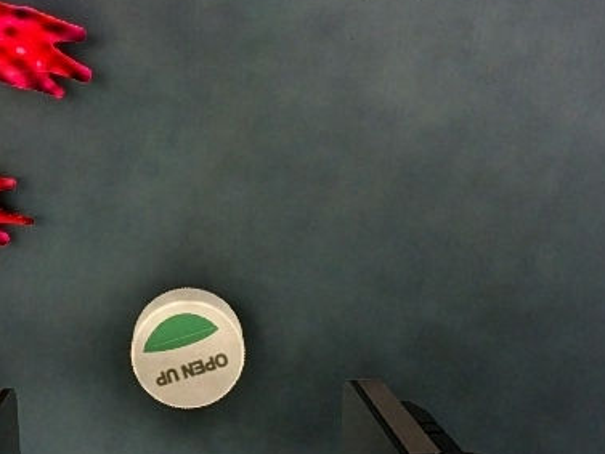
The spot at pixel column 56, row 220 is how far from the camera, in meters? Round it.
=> 0.20 m
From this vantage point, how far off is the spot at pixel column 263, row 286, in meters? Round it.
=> 0.21 m
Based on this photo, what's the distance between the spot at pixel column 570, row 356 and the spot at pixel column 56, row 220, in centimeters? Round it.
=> 16 cm
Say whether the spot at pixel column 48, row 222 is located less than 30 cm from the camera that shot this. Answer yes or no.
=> Yes
